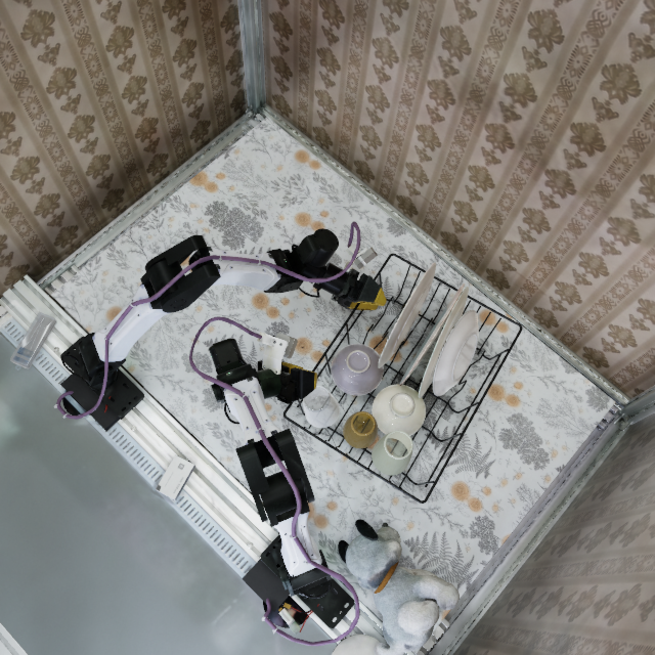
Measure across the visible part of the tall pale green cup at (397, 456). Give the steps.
True span ≈ 7.7 cm
Edges: (380, 439), (407, 466)
Span in pixels = √((407 − 380)² + (466 − 439)²) = 38 px
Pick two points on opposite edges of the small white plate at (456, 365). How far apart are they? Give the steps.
True span ≈ 19.5 cm
Edges: (436, 396), (477, 314)
Span in pixels = √((477 − 436)² + (396 − 314)²) = 92 px
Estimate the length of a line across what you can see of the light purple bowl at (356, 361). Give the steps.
True span ≈ 11.3 cm
Edges: (357, 343), (357, 396)
Span in pixels = 396 − 343 = 53 px
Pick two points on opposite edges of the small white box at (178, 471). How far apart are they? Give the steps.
True span ≈ 8.2 cm
Edges: (165, 495), (186, 459)
Span in pixels = √((186 − 165)² + (495 − 459)²) = 42 px
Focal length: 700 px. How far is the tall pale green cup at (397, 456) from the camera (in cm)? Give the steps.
Distance from the camera = focal length × true span / span in pixels = 700 × 7.7 / 38 = 141.8 cm
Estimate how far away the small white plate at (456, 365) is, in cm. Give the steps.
Distance from the camera = focal length × true span / span in pixels = 700 × 19.5 / 92 = 148.4 cm
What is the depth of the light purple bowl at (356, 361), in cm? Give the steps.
Distance from the camera = focal length × true span / span in pixels = 700 × 11.3 / 53 = 149.2 cm
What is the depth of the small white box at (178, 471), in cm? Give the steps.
Distance from the camera = focal length × true span / span in pixels = 700 × 8.2 / 42 = 136.7 cm
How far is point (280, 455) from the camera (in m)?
1.123
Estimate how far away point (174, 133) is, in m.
1.703
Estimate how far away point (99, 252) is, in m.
1.724
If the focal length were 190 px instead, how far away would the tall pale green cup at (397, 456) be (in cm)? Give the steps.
Distance from the camera = focal length × true span / span in pixels = 190 × 7.7 / 38 = 38.5 cm
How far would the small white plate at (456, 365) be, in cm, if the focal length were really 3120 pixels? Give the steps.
Distance from the camera = focal length × true span / span in pixels = 3120 × 19.5 / 92 = 661.3 cm
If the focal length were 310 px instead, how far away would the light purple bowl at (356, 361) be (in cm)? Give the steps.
Distance from the camera = focal length × true span / span in pixels = 310 × 11.3 / 53 = 66.1 cm
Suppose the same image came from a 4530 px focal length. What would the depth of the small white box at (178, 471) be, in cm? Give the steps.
Distance from the camera = focal length × true span / span in pixels = 4530 × 8.2 / 42 = 884.4 cm
